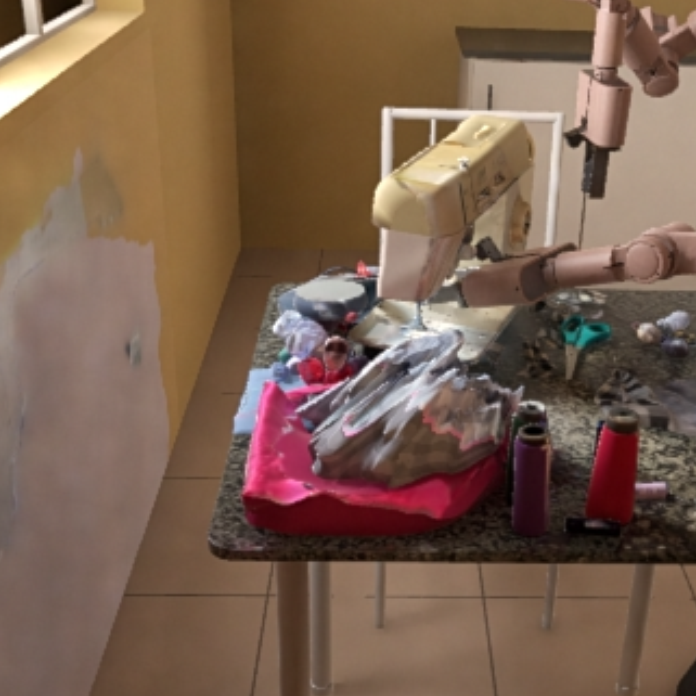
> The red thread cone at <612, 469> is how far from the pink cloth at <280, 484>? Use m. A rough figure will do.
Close to 0.3 meters.
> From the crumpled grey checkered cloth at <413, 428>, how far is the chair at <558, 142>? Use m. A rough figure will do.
Estimated: 1.2 meters.
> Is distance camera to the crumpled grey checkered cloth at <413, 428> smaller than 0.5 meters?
Nope
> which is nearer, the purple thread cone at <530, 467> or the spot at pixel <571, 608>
The purple thread cone at <530, 467> is nearer the lens.
